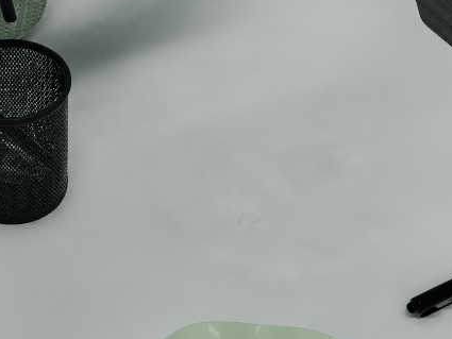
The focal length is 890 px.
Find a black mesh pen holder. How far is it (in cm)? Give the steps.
Pixel: (37, 200)
Edge pixels: (7, 39), (7, 225)
Size in pixels = 225 - 39 = 186 px
Real size ≈ 13.0 cm
Depth = focal length × real size / size in pixels = 890 × 13.0 / 186 = 62.2 cm
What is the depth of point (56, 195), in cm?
63.2
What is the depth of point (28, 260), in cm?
60.6
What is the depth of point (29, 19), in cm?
76.7
